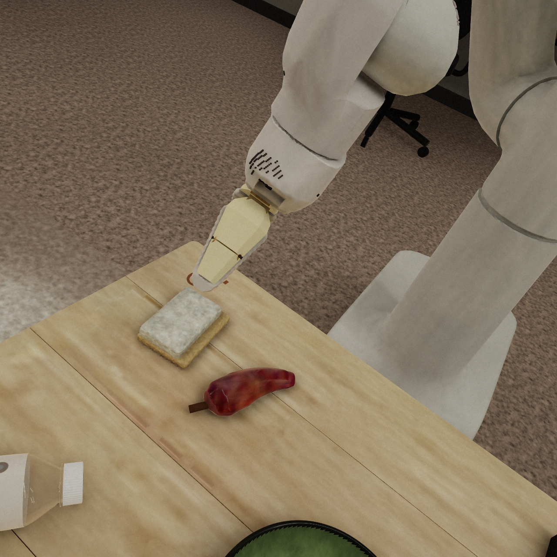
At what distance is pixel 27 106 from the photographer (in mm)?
1830

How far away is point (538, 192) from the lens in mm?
668

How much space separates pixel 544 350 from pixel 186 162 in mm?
1469

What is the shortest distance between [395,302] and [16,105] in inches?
63.92

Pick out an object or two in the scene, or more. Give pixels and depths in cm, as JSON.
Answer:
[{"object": "small kitchen sponge", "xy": [192, 319], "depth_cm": 64.5}, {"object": "dark red pepper", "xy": [249, 380], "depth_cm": 59.5}]

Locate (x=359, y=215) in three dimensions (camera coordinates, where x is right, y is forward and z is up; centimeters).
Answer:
(33.0, 194.5, 25.7)

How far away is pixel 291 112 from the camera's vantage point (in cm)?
39.4

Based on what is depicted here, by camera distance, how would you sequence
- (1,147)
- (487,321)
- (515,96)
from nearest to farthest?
(515,96)
(487,321)
(1,147)

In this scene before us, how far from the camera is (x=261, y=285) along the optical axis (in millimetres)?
1463

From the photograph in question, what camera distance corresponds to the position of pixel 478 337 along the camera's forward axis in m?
0.84

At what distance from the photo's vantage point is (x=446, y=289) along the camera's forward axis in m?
0.81

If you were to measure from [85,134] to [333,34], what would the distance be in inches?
66.63

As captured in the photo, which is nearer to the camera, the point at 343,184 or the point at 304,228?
the point at 304,228

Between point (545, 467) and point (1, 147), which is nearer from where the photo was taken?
point (545, 467)

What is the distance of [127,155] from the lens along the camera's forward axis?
5.849ft

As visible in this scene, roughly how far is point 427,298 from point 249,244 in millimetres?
497

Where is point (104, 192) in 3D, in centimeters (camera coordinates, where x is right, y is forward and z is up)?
(-57.9, 158.0, 28.7)

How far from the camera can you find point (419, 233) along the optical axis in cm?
198.1
